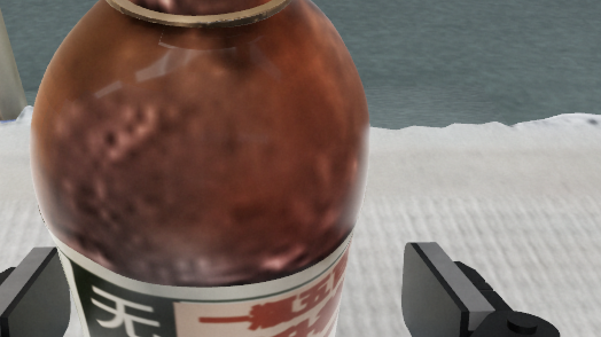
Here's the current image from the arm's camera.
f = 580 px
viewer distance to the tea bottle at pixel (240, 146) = 8.3 cm
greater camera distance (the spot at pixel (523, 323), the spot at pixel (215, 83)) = The spot at pixel (523, 323)
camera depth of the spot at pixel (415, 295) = 14.2 cm
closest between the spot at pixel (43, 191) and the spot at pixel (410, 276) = The spot at pixel (43, 191)
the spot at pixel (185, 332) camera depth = 10.1 cm
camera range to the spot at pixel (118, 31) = 8.4 cm
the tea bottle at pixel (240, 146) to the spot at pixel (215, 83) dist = 1.0 cm
